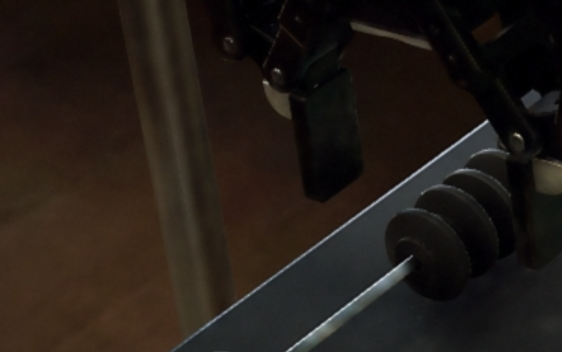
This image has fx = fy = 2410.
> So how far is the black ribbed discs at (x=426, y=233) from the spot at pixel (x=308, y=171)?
The straight-line distance between the black ribbed discs at (x=426, y=233) and the spot at pixel (x=308, y=171) is 0.04 metres.
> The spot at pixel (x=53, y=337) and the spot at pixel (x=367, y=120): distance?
Measured in 3D, the distance from the spot at pixel (x=53, y=337) to the spot at pixel (x=367, y=120) is 0.49 metres.
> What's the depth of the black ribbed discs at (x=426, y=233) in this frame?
As far as I can tell, the black ribbed discs at (x=426, y=233) are 0.73 metres from the camera.
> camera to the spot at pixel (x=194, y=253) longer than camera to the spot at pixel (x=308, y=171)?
yes
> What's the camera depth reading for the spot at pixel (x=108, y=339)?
The spot at pixel (x=108, y=339) appears at a camera distance of 2.34 metres.
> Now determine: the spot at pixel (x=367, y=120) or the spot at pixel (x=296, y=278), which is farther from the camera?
Between the spot at pixel (x=367, y=120) and the spot at pixel (x=296, y=278), the object deeper in the scene is the spot at pixel (x=367, y=120).
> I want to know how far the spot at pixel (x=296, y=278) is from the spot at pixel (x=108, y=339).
The distance of the spot at pixel (x=296, y=278) from the spot at pixel (x=108, y=339) is about 1.59 metres.
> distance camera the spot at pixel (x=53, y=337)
The distance from the camera to the spot at pixel (x=53, y=337) comes out to 2.36 metres.
